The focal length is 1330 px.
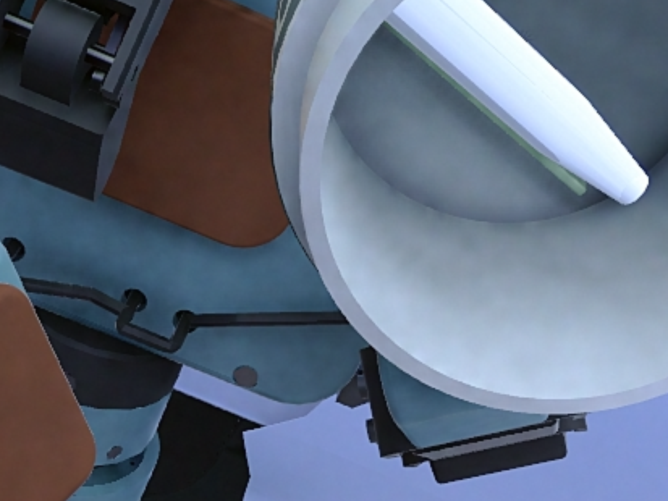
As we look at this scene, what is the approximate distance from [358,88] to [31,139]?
0.172ft

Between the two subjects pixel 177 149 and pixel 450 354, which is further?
pixel 177 149

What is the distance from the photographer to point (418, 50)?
0.165 meters

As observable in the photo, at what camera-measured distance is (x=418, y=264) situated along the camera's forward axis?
163mm

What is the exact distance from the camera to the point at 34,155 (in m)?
0.200

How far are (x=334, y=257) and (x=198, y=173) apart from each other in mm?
122

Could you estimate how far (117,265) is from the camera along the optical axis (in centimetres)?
26.8

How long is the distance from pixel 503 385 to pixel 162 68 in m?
0.122

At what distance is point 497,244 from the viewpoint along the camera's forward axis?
0.578ft

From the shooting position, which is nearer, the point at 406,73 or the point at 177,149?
the point at 406,73

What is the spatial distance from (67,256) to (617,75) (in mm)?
134

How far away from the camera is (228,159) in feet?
0.826

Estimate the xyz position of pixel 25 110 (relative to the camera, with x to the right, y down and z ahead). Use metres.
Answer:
(-0.043, -0.020, 0.189)

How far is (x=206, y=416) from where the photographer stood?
107.0cm

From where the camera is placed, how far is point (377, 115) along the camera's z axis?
0.174 metres

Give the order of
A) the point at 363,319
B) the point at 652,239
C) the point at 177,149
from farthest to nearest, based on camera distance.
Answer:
1. the point at 177,149
2. the point at 652,239
3. the point at 363,319

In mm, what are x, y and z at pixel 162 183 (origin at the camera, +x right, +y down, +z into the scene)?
(-33, -13, 255)

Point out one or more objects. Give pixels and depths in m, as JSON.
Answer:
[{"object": "white tapered cylinder", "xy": [552, 133], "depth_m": 0.166}]
